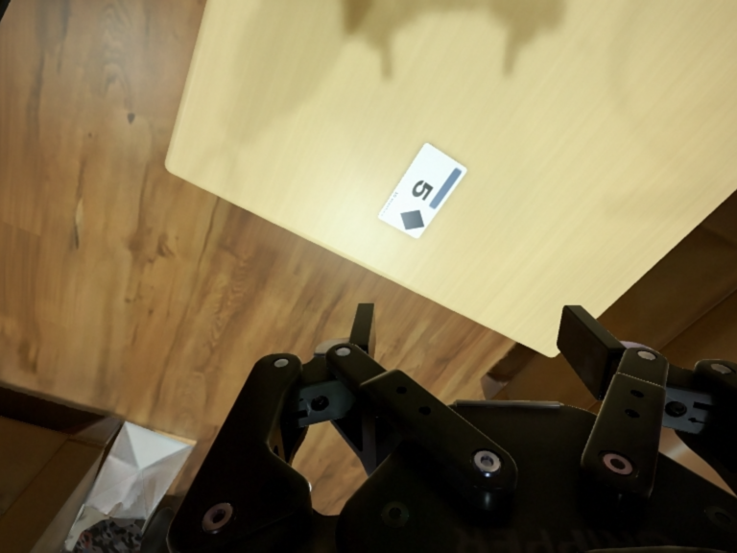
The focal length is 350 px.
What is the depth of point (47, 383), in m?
1.06
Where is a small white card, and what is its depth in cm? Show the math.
Pixel: (420, 193)
Edge pixels: (398, 229), (446, 155)
Size in pixels = √((446 - 398)² + (229 - 155)²) = 88 px
Real size ≈ 8.5 cm
Depth = focal length × real size / size in pixels = 350 × 8.5 / 88 = 33.8 cm
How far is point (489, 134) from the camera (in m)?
0.32
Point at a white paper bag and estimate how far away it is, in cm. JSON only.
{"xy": [130, 465], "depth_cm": 110.5}
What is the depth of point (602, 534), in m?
0.06
